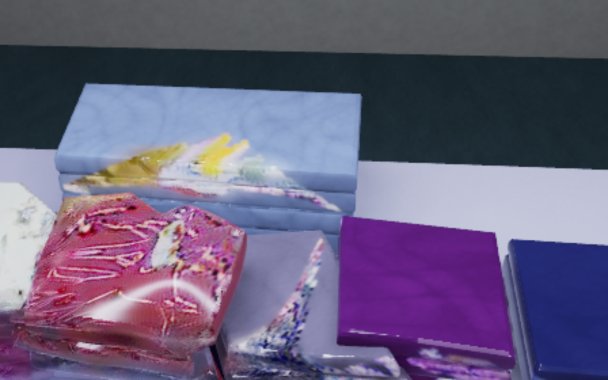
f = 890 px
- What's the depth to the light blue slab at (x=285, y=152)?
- The camera is 193 centimetres from the light blue slab at (x=285, y=152).
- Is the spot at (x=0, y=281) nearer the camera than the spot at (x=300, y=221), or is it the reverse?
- The spot at (x=0, y=281) is in front.
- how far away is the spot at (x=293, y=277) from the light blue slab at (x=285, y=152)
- approx 29 centimetres
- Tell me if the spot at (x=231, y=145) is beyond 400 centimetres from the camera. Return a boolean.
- False
